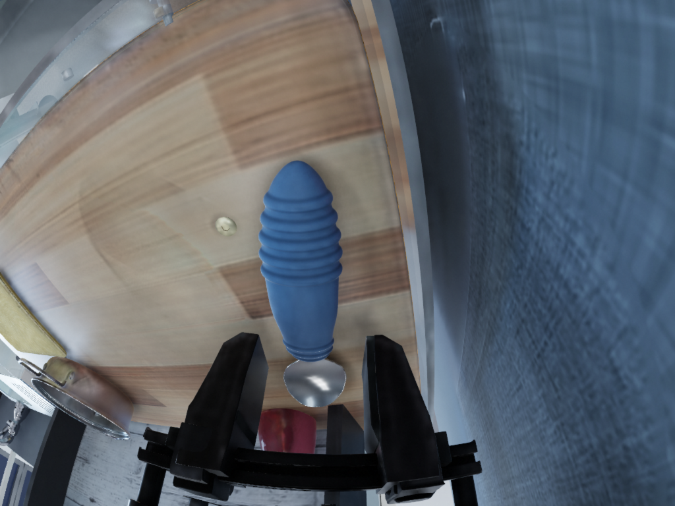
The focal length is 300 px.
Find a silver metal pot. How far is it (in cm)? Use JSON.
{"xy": [69, 378], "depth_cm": 14.4}
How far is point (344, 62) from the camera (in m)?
0.063
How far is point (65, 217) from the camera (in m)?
0.085
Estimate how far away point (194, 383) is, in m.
0.160
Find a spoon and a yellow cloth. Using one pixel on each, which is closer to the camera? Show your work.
Spoon: pixel (309, 311), depth ≈ 8.9 cm
Yellow cloth: pixel (37, 339), depth ≈ 13.2 cm
Depths: 8.9 < 13.2
Answer: spoon
